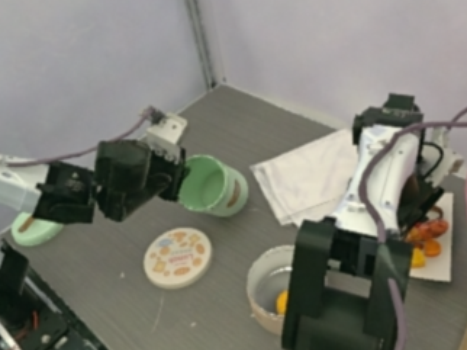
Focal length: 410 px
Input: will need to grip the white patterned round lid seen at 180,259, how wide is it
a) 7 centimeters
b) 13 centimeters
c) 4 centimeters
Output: b
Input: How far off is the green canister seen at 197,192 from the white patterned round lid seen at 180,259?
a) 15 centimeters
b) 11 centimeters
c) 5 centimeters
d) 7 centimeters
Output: a
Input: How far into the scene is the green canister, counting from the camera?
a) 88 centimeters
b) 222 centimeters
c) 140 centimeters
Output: a
